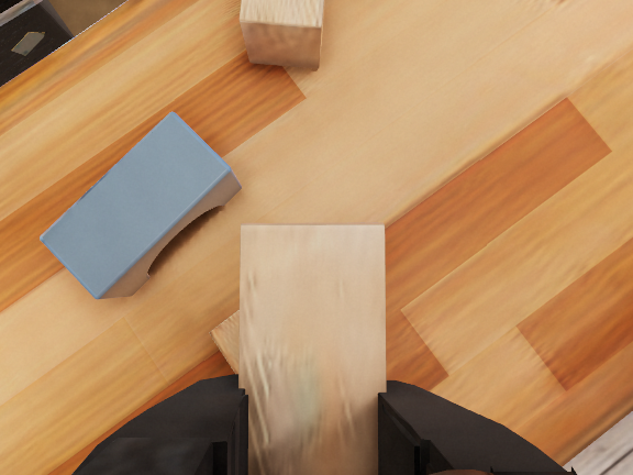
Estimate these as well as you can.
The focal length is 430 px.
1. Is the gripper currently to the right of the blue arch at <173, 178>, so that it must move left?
Yes
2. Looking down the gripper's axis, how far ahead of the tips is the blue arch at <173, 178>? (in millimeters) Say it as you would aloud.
Forty-five millimetres
